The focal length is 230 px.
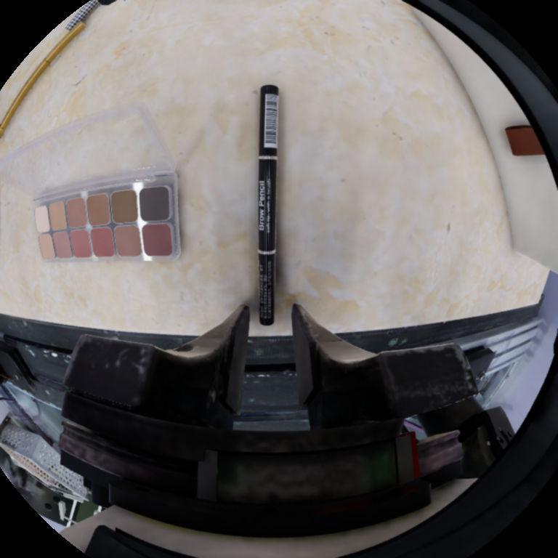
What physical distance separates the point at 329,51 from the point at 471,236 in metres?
0.173

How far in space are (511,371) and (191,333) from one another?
21.44 inches

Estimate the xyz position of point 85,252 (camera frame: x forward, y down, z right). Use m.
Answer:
(0.118, -0.018, -0.131)

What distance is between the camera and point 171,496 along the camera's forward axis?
0.022m

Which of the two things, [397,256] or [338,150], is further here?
[397,256]

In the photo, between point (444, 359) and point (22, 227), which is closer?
point (444, 359)

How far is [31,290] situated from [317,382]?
255 mm

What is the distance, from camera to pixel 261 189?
0.375 feet

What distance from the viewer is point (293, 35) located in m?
0.083

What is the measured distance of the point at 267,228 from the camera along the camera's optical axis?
122 mm

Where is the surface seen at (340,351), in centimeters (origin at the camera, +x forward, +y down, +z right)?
(7.5, 2.5, 2.1)

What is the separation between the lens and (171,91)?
0.093 m

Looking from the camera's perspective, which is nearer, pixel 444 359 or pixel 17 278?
pixel 444 359

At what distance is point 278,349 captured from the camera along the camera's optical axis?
17.1 centimetres

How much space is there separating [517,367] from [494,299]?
0.978ft

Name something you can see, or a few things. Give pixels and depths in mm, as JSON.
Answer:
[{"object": "eyeshadow palette", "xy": [108, 198], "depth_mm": 106}]

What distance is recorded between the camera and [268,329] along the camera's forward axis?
0.525 feet

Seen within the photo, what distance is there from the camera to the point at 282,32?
8.2cm
